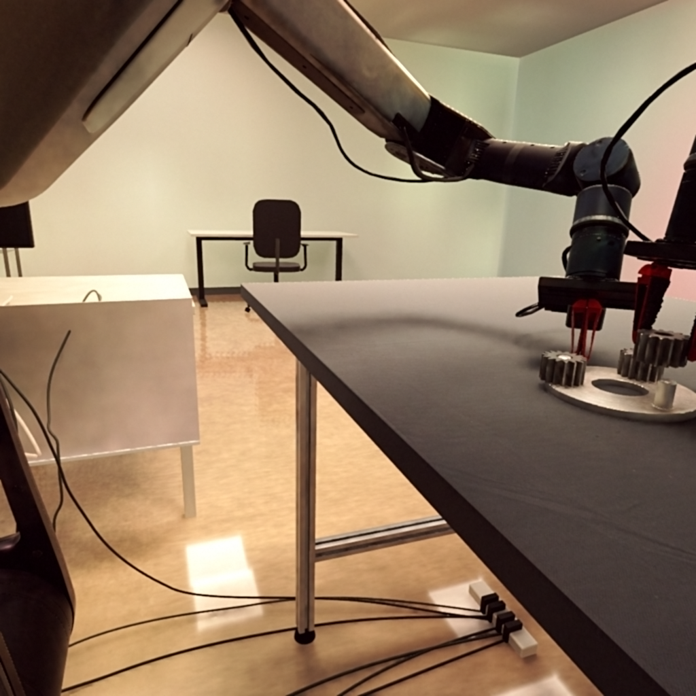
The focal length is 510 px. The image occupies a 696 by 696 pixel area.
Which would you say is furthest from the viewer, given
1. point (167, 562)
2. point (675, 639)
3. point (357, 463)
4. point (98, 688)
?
point (357, 463)

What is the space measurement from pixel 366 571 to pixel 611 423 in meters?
1.287

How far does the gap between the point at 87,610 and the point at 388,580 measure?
836 mm

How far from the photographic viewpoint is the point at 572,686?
3.935ft

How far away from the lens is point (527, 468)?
1.178 feet

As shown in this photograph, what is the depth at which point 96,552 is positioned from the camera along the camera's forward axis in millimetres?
1611

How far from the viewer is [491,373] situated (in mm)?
566

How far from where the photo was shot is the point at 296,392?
3.749 ft

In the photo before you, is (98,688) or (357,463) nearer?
(98,688)

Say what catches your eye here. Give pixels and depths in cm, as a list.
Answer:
- planetary gear (652, 353): 45.0 cm
- silver carrier plate (678, 402): 47.2 cm
- silver gear (563, 372): 50.2 cm

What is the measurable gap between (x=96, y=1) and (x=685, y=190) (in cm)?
44.6

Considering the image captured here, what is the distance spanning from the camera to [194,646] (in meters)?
1.279

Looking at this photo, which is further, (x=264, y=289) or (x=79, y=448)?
(x=79, y=448)

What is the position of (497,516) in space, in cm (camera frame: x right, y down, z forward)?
(8.8, 9.9, 30.2)

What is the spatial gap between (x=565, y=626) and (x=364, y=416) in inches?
10.09

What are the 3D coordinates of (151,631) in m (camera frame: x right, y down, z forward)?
(-0.506, 0.730, 1.322)

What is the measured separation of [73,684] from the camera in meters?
1.172

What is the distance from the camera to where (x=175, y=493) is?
1.945 metres
